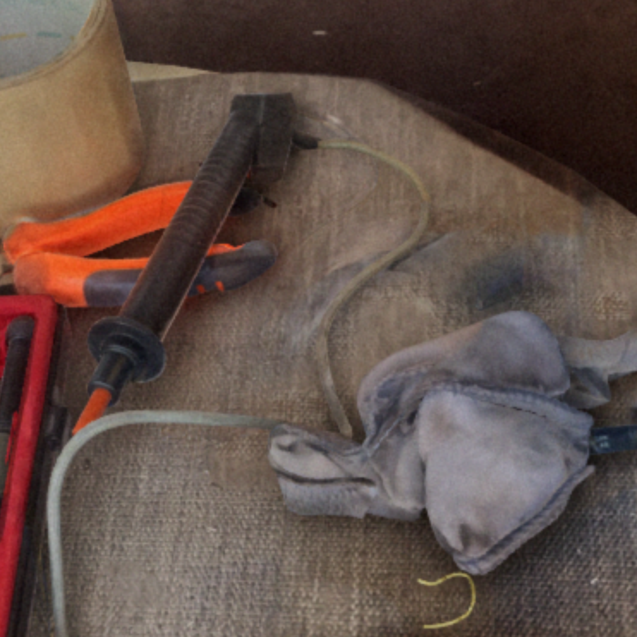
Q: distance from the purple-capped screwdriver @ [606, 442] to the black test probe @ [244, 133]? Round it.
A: 7 in
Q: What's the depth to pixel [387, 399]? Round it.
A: 17 in
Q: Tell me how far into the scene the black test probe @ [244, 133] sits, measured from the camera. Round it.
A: 21 in
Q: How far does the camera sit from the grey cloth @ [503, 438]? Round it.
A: 17 in
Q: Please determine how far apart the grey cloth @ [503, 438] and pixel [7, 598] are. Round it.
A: 6 in
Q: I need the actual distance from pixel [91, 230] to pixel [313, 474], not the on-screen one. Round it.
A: 6 in
